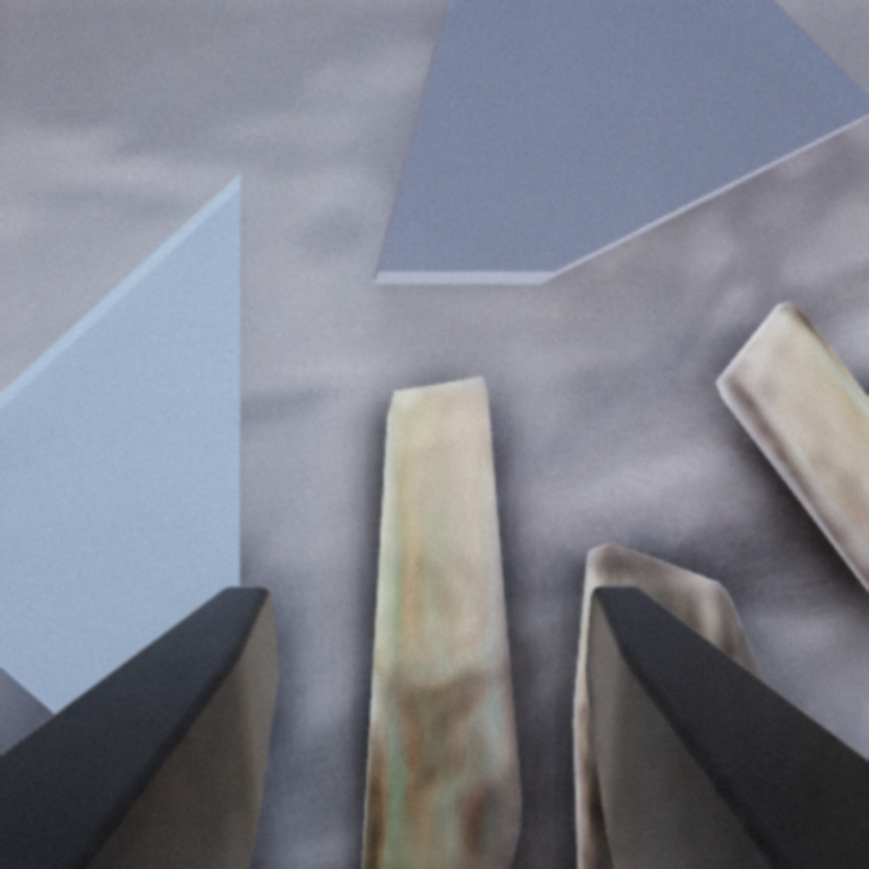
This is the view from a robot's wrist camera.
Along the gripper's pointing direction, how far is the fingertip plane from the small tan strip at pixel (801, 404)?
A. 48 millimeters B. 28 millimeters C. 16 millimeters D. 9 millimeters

B

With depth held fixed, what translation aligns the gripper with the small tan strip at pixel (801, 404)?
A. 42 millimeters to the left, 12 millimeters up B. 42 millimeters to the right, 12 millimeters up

B

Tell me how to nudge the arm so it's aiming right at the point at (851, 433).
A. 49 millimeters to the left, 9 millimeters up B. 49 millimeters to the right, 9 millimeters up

B

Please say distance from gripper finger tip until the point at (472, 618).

14 millimeters

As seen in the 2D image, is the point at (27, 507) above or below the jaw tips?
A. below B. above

B

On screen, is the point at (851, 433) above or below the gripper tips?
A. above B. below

A

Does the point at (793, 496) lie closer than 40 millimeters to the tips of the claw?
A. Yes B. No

B

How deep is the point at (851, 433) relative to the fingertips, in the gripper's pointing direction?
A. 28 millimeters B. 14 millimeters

A

